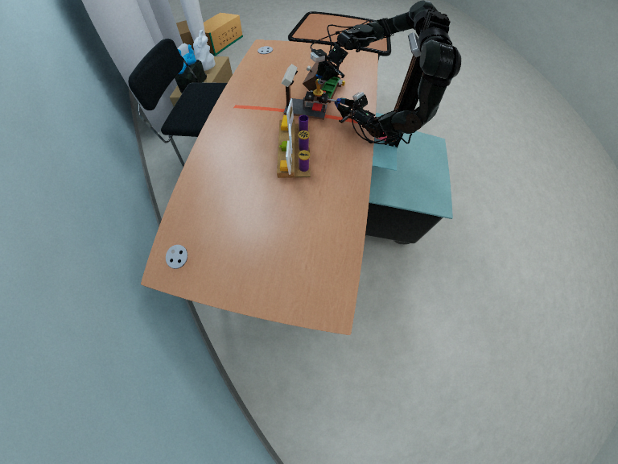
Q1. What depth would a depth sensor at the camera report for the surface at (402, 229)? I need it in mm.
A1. 1390 mm

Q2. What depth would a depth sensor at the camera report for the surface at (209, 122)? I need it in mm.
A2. 1053 mm

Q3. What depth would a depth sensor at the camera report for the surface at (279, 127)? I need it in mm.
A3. 1001 mm

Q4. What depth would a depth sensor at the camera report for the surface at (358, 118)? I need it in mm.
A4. 963 mm

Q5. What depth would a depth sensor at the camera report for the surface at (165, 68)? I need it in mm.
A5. 1227 mm

